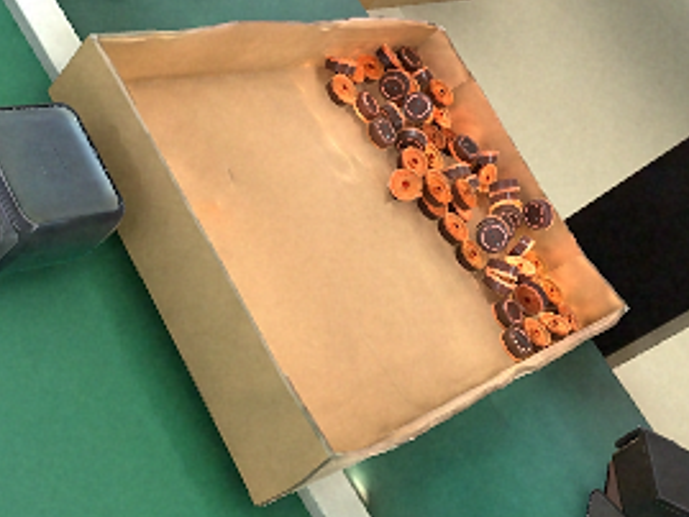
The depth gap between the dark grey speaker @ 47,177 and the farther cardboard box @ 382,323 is 0.22m.
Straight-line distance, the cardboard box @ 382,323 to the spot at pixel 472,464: 0.12m.
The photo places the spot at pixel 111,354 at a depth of 0.72m.
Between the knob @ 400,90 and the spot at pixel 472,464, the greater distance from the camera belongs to the knob @ 400,90.
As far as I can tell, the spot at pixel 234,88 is 0.93m from the camera.
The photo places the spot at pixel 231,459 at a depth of 0.74m.
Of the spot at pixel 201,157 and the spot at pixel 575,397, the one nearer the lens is the spot at pixel 201,157.
